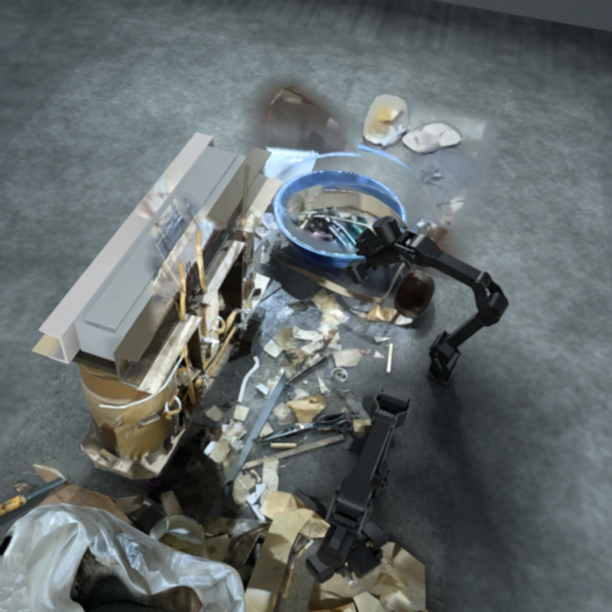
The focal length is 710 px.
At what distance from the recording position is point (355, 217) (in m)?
2.56

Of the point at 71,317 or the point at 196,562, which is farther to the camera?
the point at 196,562

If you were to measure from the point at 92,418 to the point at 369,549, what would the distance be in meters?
0.69

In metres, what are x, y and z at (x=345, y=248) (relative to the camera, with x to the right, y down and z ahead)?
(0.136, -0.199, 2.454)

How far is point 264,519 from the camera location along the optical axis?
179.9 centimetres

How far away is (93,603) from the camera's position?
162.5 cm

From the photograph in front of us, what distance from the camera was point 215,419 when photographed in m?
1.99

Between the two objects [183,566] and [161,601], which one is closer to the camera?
[183,566]

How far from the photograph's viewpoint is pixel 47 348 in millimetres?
1463

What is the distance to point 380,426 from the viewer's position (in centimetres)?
151.9

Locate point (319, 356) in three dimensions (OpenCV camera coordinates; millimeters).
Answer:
(42, 154, 2160)

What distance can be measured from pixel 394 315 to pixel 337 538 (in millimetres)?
1004

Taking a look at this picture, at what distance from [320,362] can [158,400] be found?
2.221 feet

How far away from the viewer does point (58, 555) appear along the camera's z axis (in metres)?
1.38

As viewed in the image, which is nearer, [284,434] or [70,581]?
[70,581]

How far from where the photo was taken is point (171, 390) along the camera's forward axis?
5.337 ft

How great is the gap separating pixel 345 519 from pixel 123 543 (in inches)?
18.08

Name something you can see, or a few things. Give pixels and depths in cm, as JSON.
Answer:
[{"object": "long beige strip", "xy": [261, 461], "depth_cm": 191.0}]
